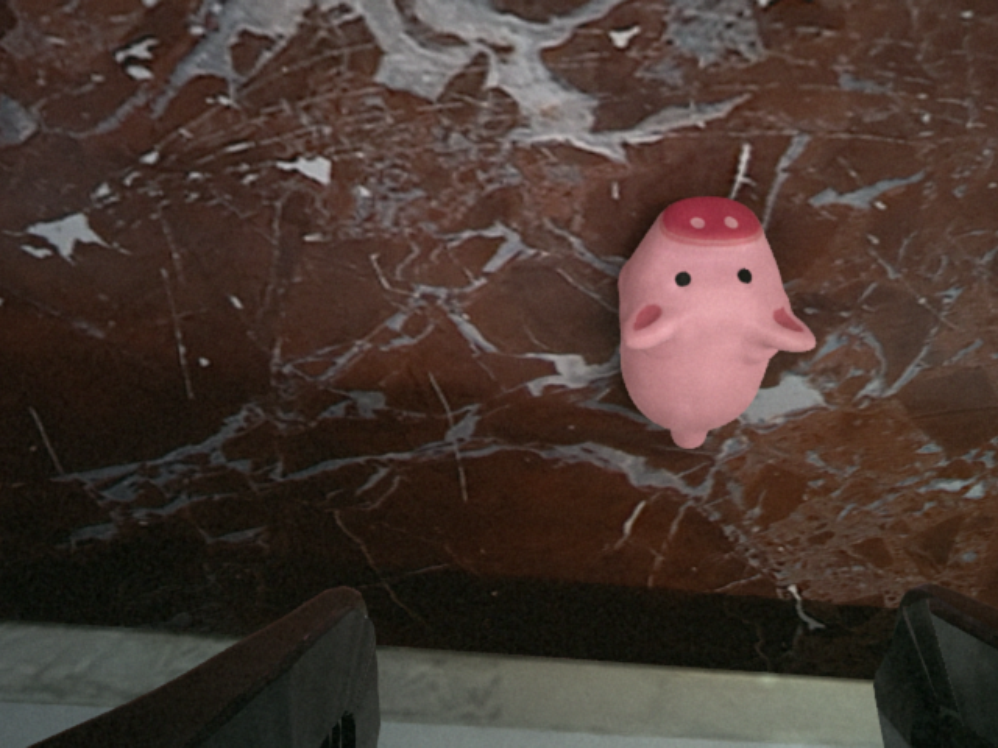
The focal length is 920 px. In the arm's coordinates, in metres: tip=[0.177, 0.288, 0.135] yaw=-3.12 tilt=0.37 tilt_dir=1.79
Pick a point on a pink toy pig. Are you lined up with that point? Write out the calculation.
Pink toy pig: pixel (722, 268)
Spot straight below the gripper: (556, 179)
Gap right in the picture ≈ 0.029 m
Gap up in the picture ≈ -0.009 m
Picture right, in the arm's axes = (cos(yaw), sin(yaw)) = (cos(-3.12), sin(-3.12)) = (-1.000, -0.022)
Picture up, in the arm's axes = (-sin(yaw), cos(yaw)) = (0.022, -1.000)
Move = gap right * picture right + gap up * picture up = 0.029 * (-1.000, -0.022) + (-0.009) * (0.022, -1.000) = (-0.029, 0.008) m
Goal = tip + move = (0.177, 0.288) + (-0.029, 0.008) = (0.148, 0.296) m
Distance to move = sqrt((-0.029)^2 + 0.008^2) = 0.030 m
Lined up (within 0.02 m)? 0.030 >= 0.02, so no
